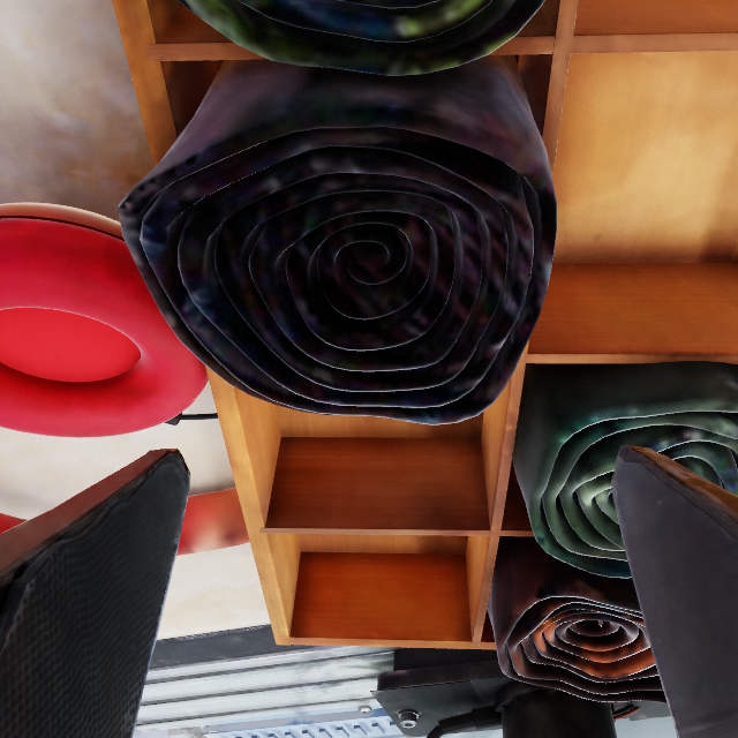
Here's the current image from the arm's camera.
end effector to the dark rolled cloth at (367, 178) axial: 0.040 m
